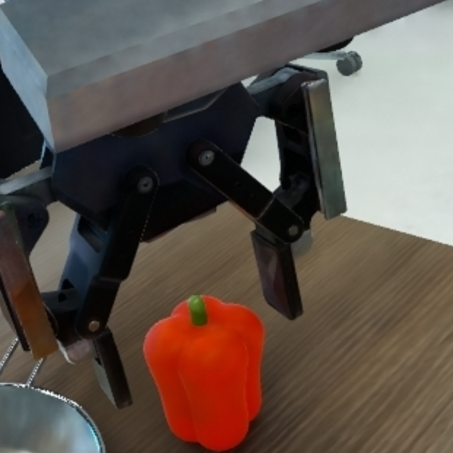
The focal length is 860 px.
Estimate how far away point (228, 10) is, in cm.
20.2
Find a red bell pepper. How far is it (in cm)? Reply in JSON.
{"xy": [202, 332], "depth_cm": 35.0}
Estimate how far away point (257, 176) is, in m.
2.081
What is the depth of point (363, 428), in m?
0.366
